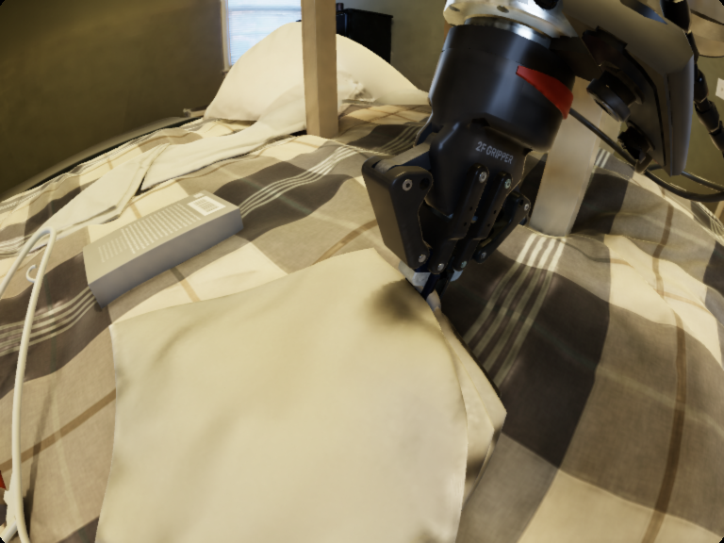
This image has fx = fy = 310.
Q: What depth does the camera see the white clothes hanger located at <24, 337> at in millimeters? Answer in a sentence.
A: The photo places the white clothes hanger located at <24, 337> at a depth of 121 mm.
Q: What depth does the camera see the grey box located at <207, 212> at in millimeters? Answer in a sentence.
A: The photo places the grey box located at <207, 212> at a depth of 298 mm.
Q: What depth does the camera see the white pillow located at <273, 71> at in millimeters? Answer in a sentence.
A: The photo places the white pillow located at <273, 71> at a depth of 635 mm.
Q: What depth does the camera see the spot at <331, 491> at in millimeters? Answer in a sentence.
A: The photo places the spot at <331, 491> at a depth of 99 mm.
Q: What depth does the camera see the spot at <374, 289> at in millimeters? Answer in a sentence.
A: The photo places the spot at <374, 289> at a depth of 188 mm.
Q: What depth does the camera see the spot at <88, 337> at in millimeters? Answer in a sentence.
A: The photo places the spot at <88, 337> at a depth of 191 mm.
